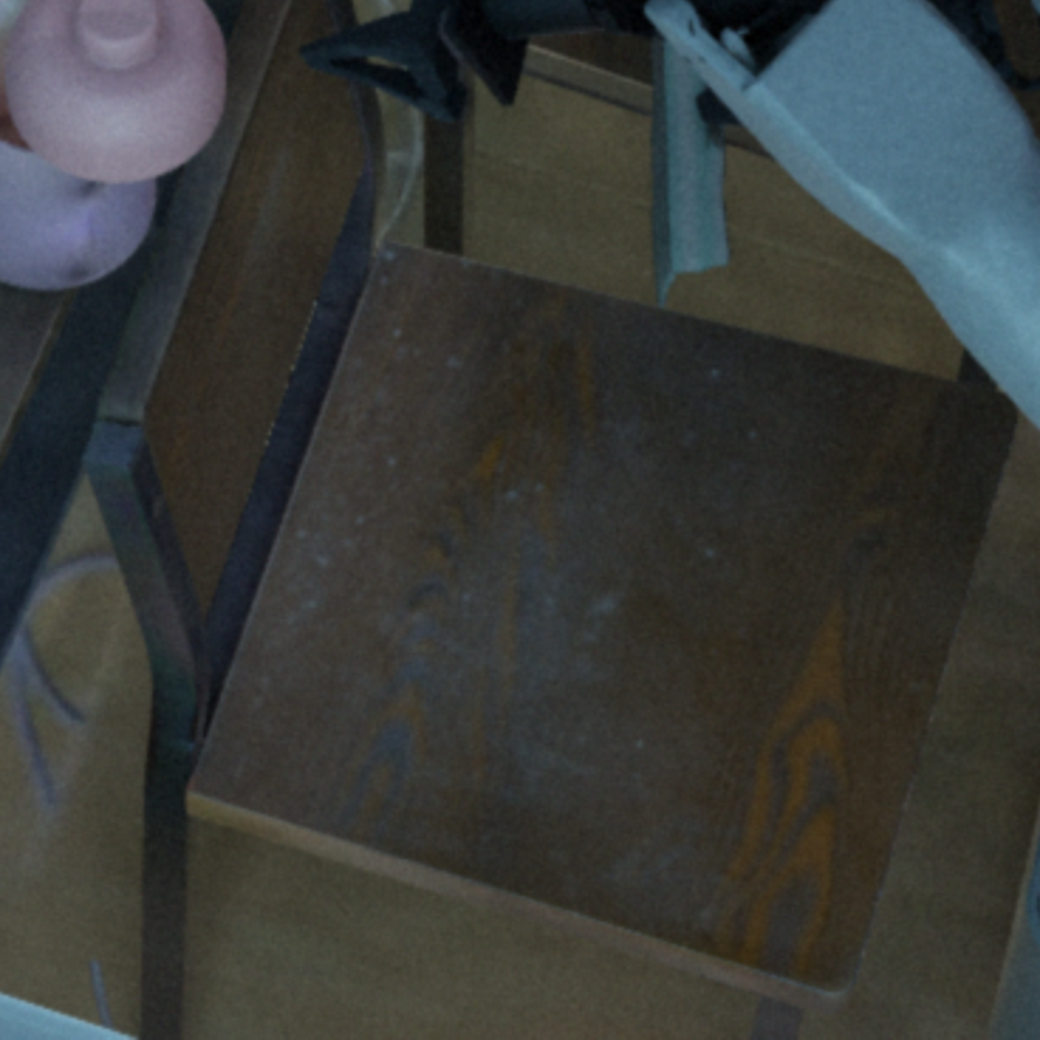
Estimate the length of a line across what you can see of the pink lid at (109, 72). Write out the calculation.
Actual size ≈ 10.7 cm
Edge pixels: (6, 72), (226, 72)
Size in pixels = 226 - 6 = 220 px
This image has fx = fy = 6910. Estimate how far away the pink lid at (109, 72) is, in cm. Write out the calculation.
Depth = focal length · actual size / size in pixels = 6910 · 10.7 / 220 = 336.1 cm
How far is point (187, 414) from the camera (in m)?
3.535
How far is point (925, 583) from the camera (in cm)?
381.7
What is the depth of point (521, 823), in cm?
372.1
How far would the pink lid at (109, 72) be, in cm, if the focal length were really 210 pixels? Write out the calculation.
Depth = focal length · actual size / size in pixels = 210 · 10.7 / 220 = 10.2 cm
